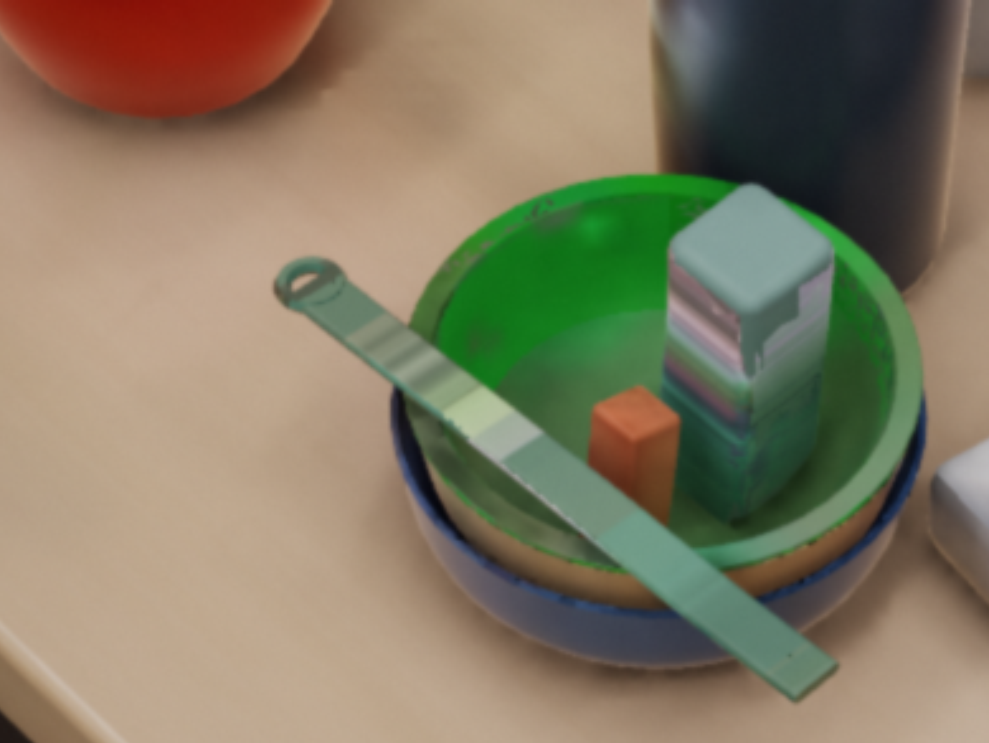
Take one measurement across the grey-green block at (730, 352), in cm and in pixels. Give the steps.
Real size: about 4.4 cm
Opposite edges: (664, 349), (823, 358)
Size in pixels = sqrt((823 - 664)^2 + (358 - 349)^2) = 159 px
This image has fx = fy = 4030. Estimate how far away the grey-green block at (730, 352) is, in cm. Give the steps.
Distance from the camera = focal length * real size / size in pixels = 4030 * 4.4 / 159 = 111.5 cm
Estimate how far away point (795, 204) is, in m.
1.155
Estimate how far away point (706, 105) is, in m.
1.148
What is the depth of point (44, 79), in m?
1.261
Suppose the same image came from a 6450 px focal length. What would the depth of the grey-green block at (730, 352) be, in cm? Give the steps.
Distance from the camera = focal length * real size / size in pixels = 6450 * 4.4 / 159 = 178.5 cm
